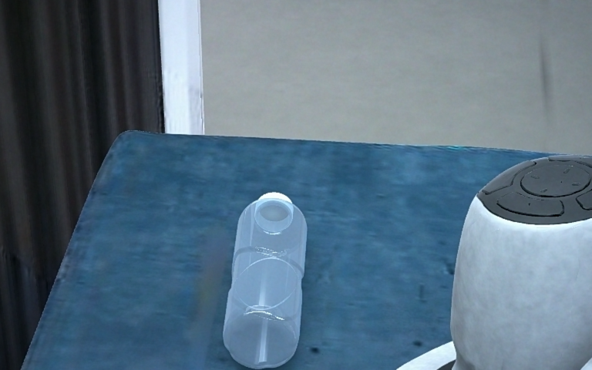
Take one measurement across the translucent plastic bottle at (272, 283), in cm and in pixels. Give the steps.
Actual size ≈ 5.3 cm
Edge pixels: (232, 278), (301, 288)
Size in the image = √((301 - 232)² + (288 - 278)²) = 70 px
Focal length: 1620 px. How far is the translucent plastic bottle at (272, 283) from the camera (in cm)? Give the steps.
Distance = focal length × actual size / size in the image = 1620 × 5.3 / 70 = 122.7 cm
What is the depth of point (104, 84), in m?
1.823
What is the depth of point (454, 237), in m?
1.323
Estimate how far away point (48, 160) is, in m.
1.789
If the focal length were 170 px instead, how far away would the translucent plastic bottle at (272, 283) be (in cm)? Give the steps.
Distance = focal length × actual size / size in the image = 170 × 5.3 / 70 = 12.9 cm
